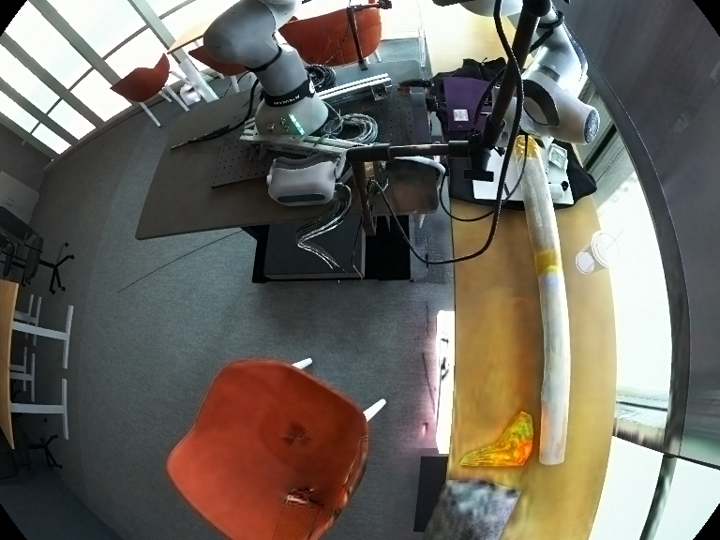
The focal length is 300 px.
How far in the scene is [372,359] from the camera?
4.423 feet

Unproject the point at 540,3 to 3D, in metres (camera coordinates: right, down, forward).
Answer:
(0.133, -0.196, 0.123)

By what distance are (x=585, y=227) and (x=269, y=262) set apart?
1291 millimetres

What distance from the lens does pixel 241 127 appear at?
84.2cm

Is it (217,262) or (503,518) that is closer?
(503,518)

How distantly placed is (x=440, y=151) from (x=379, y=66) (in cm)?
68.4

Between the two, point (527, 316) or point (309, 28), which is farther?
point (309, 28)

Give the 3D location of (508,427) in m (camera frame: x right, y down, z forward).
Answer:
(0.345, 0.367, 0.559)

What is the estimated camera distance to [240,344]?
58.97 inches

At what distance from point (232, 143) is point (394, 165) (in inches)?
20.76

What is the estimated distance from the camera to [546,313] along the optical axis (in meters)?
0.570

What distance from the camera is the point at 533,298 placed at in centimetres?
63.7

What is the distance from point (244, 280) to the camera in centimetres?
160.2

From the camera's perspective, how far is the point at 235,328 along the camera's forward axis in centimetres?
153.0

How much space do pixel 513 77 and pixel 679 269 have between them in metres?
0.579

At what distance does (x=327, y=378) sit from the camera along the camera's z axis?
1.362 m

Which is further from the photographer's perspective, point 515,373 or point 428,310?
point 428,310
